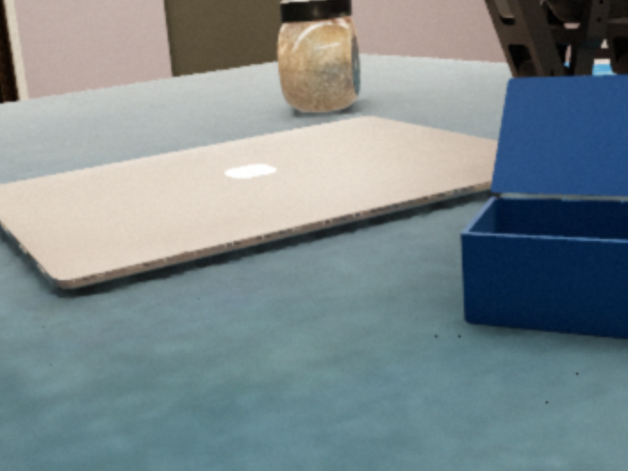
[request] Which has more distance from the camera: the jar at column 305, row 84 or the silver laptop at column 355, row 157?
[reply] jar
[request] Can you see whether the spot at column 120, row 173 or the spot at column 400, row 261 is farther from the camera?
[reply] spot at column 120, row 173
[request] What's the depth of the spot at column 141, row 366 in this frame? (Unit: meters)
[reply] 0.319
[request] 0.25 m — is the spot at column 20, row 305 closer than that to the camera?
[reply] no
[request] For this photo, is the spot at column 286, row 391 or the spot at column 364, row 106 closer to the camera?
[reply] spot at column 286, row 391
